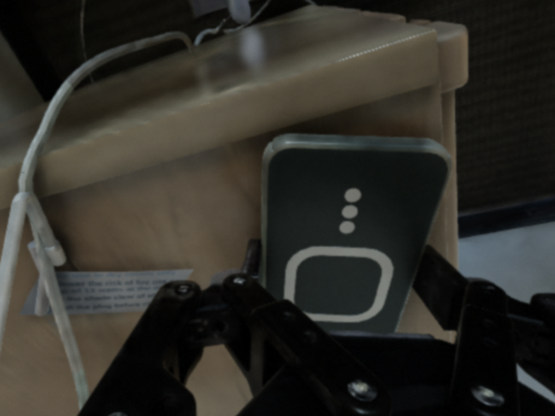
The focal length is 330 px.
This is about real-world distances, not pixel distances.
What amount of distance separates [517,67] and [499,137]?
176 mm

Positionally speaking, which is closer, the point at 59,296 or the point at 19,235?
the point at 19,235

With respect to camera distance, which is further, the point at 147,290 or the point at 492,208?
the point at 492,208

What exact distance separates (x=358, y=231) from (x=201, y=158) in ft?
0.250

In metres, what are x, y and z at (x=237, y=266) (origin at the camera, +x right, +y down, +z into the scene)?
(-0.022, 0.032, 0.181)

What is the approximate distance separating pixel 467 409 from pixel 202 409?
0.251 meters

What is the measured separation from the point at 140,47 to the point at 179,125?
0.075 metres

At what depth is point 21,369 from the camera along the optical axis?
24.1cm

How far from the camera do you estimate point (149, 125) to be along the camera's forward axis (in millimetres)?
135

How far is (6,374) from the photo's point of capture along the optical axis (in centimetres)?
24.5

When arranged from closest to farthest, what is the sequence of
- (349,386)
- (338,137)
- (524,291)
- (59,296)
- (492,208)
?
(349,386), (338,137), (59,296), (524,291), (492,208)

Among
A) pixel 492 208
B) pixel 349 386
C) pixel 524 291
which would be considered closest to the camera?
pixel 349 386

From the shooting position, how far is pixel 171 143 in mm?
139

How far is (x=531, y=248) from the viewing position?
87.2 centimetres

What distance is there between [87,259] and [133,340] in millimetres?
117

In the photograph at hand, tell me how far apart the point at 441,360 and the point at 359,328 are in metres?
0.094

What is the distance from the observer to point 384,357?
0.088 meters

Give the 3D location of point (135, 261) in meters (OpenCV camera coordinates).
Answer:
(-0.079, 0.030, 0.181)

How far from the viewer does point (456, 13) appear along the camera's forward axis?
0.737 m

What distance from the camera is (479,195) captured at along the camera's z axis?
0.989 m

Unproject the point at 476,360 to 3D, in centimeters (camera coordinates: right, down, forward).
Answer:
(4.6, 3.5, 7.9)

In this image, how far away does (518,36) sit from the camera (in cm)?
76.1

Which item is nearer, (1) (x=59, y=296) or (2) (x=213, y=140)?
(2) (x=213, y=140)
